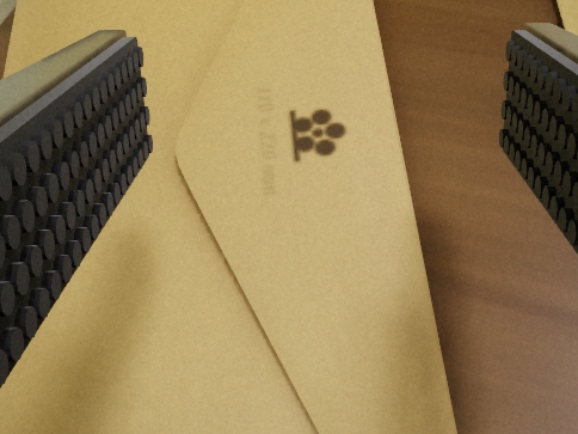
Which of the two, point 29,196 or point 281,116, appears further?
point 281,116

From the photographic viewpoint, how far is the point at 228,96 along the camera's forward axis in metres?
0.203

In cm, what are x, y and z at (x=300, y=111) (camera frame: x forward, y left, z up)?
(19.8, -0.3, 2.7)

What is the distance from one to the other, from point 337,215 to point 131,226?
0.050m

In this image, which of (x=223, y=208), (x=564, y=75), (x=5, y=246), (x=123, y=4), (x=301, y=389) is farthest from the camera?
(x=123, y=4)

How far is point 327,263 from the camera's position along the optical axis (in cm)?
17.2

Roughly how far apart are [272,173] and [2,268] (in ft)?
0.388

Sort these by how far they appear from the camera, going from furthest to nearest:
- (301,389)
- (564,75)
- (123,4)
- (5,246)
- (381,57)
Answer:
(123,4), (381,57), (301,389), (564,75), (5,246)

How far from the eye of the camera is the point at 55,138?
84 mm

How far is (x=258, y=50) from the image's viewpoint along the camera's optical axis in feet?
0.694

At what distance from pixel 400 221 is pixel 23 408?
0.091 metres

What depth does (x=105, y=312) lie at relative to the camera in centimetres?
17.5

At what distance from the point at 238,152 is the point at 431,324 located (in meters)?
0.065

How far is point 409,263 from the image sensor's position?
0.170m

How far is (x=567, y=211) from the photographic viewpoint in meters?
0.094

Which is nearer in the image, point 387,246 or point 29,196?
point 29,196

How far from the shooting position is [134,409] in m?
0.161

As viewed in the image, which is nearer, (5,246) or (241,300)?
(5,246)

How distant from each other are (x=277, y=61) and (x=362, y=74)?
2.3cm

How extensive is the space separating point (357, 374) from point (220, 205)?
2.12 inches

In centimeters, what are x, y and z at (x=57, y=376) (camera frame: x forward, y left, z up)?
(16.8, 5.0, -3.4)

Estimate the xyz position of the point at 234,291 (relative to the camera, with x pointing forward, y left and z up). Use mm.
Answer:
(173, 12, -17)

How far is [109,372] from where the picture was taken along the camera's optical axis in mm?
167
